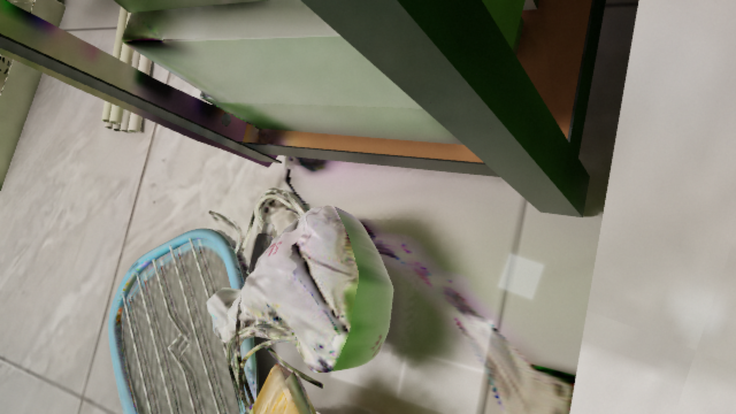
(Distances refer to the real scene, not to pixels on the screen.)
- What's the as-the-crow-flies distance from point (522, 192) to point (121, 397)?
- 51.2 centimeters
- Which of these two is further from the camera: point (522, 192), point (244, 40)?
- point (522, 192)
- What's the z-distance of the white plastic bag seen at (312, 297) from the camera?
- 45.4 centimeters
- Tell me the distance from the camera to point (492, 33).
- 25.5 centimeters
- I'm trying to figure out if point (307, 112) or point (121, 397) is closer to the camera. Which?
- point (307, 112)
